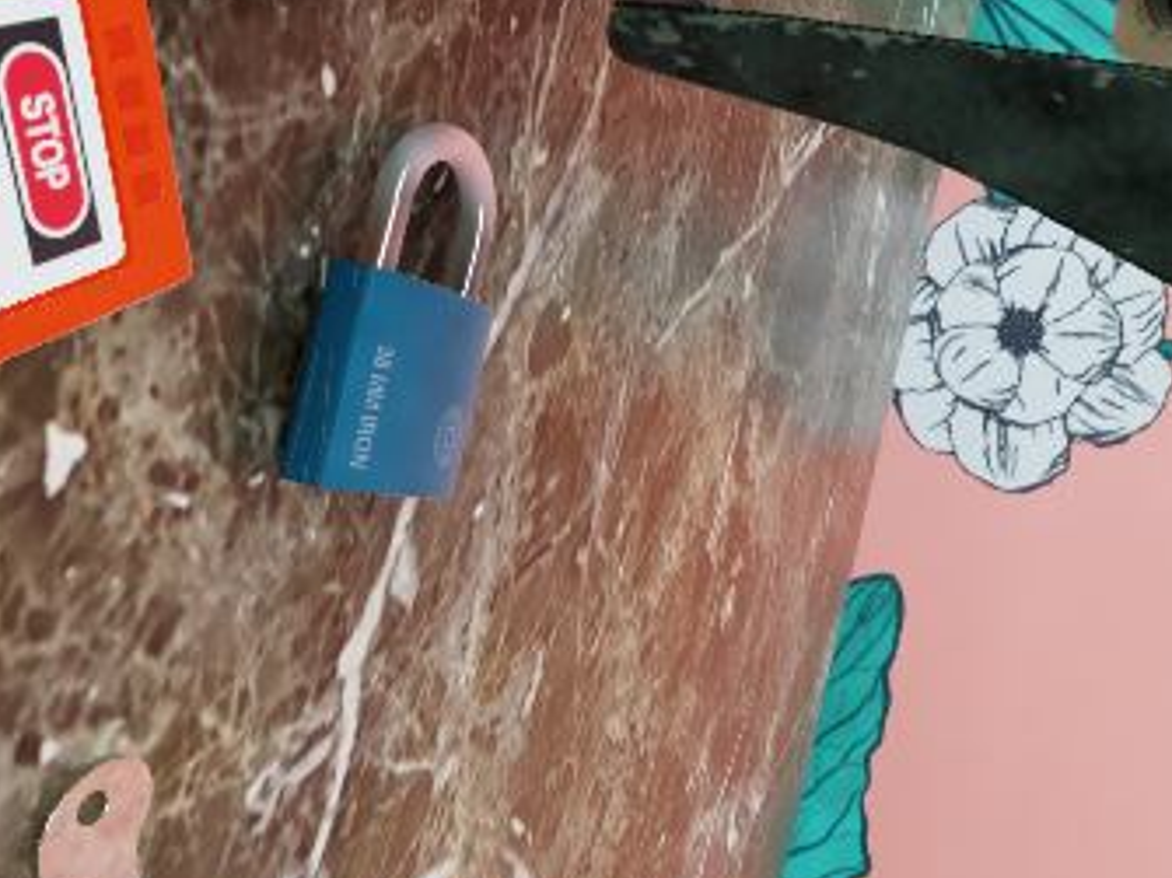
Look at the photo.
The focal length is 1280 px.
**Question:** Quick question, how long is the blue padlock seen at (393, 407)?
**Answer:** 6 cm

